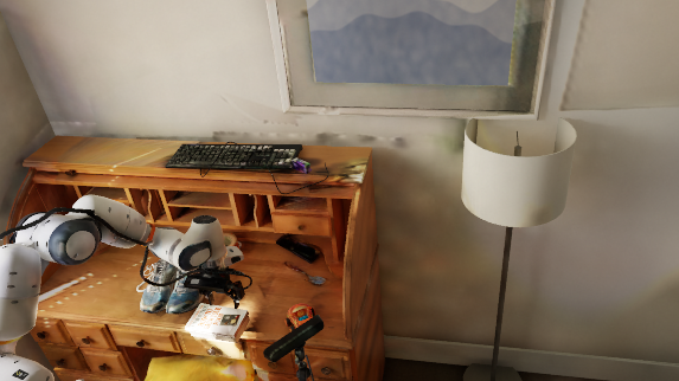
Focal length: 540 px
Which is nearer to the camera, would you say: the black case seen at (303, 251) or the spot at pixel (616, 120)?
the spot at pixel (616, 120)
I'd like to know which is nearer the camera: the black keyboard seen at (196, 160) or the spot at pixel (6, 323).
the spot at pixel (6, 323)
Camera distance of the white book seen at (215, 317)? No need to be exact.
approx. 1.8 metres
Let me know whether the wooden furniture seen at (140, 337) is farther from the camera than 1 metre. Yes or no?
yes
